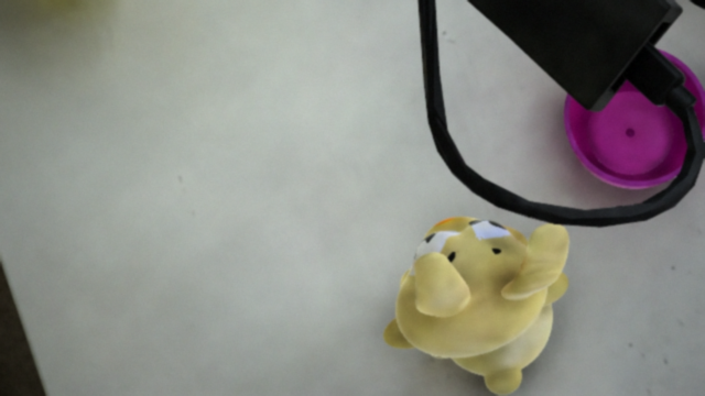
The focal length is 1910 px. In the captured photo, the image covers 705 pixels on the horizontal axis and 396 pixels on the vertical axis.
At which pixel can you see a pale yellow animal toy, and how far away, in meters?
(448, 311), 0.696 meters

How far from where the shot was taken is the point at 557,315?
0.80m

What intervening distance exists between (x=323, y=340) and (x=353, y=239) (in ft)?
0.15

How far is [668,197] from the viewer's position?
1.695 ft

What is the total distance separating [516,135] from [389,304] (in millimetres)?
90

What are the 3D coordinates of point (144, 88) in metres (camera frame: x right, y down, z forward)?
(-0.090, -0.047, 0.824)

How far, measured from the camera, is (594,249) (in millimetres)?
800

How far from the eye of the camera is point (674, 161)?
0.80 m

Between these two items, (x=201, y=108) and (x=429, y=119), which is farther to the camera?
(x=201, y=108)

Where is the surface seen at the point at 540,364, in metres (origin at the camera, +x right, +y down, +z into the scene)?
(0.078, 0.069, 0.792)

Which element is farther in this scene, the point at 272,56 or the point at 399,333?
the point at 272,56

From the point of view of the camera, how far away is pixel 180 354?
802mm

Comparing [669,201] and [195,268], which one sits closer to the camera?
[669,201]

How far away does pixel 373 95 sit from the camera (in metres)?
0.82

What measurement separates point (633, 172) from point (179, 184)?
19.3 cm

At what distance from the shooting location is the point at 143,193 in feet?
2.68

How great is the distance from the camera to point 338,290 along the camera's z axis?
0.80m

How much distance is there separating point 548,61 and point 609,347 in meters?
0.28
